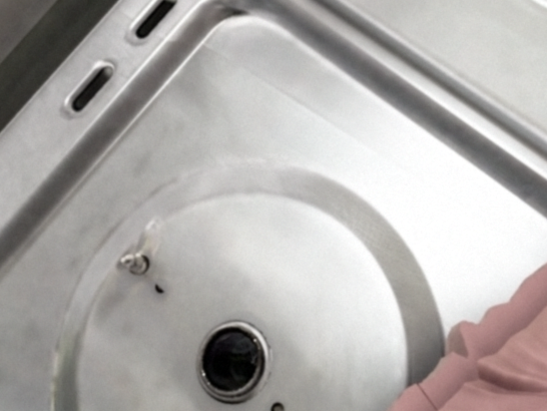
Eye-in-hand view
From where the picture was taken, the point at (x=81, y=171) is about 286 millimeters away.
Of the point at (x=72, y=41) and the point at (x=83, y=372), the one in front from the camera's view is the point at (x=83, y=372).
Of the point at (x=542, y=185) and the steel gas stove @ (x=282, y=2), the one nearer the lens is the point at (x=542, y=185).
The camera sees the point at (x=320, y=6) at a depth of 262 millimeters.
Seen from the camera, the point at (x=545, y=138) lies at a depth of 231 millimeters.
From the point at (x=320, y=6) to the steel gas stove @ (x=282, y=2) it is 17 millimeters.
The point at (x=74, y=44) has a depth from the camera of 304 millimeters.
